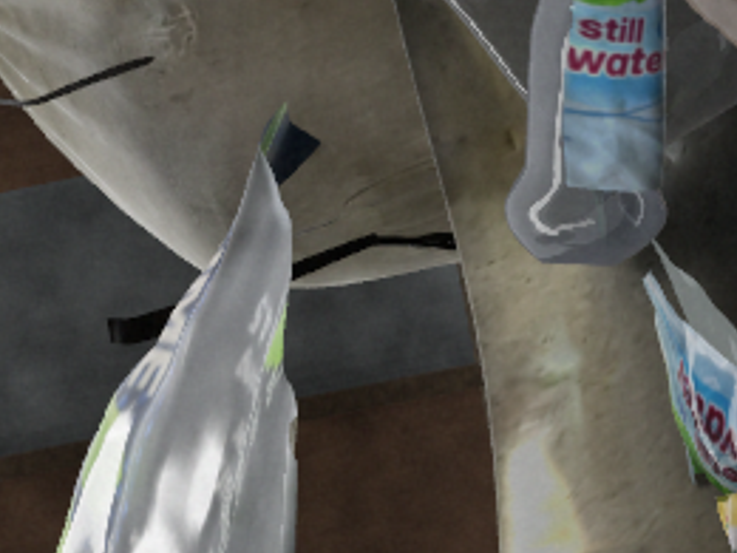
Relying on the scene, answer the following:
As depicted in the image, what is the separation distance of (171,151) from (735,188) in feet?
0.865

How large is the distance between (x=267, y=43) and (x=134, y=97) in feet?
0.217

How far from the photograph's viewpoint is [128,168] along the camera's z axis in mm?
765

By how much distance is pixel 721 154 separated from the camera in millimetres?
578

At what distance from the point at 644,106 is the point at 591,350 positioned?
0.421 ft

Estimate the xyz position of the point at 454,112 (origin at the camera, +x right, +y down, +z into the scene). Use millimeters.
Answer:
(32, -63, 623)

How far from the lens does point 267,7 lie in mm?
676

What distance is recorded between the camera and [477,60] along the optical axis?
62.0 cm

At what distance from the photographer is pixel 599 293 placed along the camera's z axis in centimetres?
59.2

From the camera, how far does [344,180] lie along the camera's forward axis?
75.9 cm

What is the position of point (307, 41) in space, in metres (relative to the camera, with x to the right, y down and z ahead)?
(-0.027, -0.102, 0.698)

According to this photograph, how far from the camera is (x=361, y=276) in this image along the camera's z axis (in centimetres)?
86.9

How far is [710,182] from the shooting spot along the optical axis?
579mm

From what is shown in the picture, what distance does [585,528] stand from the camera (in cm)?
54.3

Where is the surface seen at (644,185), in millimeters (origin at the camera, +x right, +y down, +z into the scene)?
(80, -26, 481)
